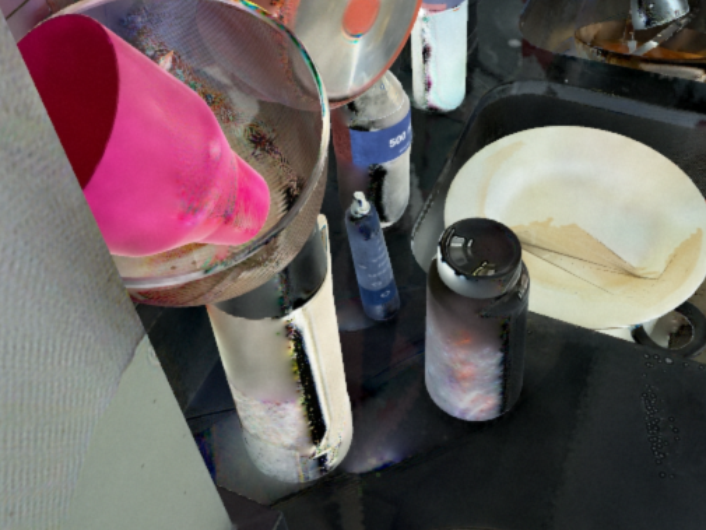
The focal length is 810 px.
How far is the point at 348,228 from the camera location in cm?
63.1

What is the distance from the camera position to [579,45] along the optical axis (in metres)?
1.035

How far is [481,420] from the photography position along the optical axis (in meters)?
0.643

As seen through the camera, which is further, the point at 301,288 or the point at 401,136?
the point at 401,136

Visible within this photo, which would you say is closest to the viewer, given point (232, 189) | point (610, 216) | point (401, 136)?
point (232, 189)

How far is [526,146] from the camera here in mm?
873

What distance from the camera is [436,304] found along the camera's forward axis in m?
0.561

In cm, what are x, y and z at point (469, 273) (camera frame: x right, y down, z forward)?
(7.7, 0.6, 53.6)

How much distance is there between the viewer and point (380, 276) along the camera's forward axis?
2.204 ft

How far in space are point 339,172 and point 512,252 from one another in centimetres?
25.2

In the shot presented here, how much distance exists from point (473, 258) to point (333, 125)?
22.1 cm

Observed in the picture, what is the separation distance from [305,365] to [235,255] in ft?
0.617

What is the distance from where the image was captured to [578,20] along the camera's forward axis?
1195 mm

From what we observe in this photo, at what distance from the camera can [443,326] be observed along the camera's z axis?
570mm

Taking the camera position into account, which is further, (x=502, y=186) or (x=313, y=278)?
(x=502, y=186)

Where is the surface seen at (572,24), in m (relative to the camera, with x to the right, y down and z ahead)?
(0.328, -0.359, 1.201)

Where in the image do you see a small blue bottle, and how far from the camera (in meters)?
(359, 232), 0.627 meters

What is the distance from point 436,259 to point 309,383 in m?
0.127

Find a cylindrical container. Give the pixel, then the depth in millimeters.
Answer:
(466, 379), 603 millimeters
